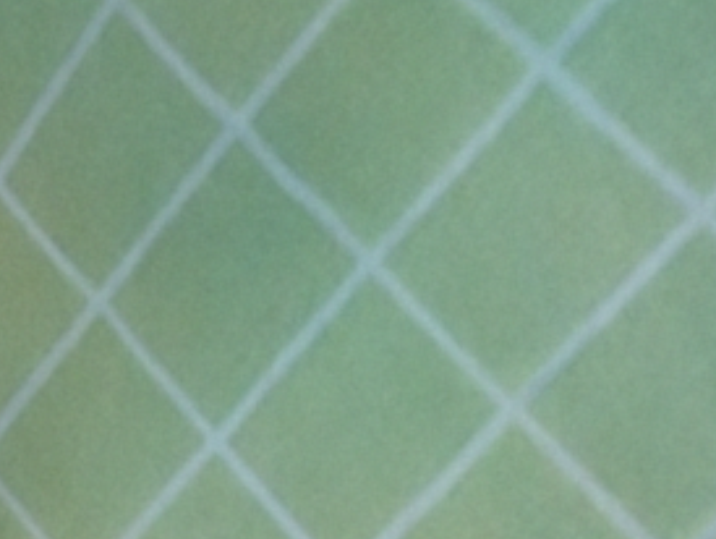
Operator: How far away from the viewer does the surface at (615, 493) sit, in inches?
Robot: Approx. 8.8 inches
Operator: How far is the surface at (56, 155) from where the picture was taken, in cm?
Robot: Approx. 27.6 centimetres
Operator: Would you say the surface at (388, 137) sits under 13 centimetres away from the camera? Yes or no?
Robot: No
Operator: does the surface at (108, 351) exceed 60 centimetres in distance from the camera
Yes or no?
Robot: No
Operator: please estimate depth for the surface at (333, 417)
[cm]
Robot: Approx. 24.6 centimetres
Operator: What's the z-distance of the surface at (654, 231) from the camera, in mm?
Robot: Approx. 224 millimetres
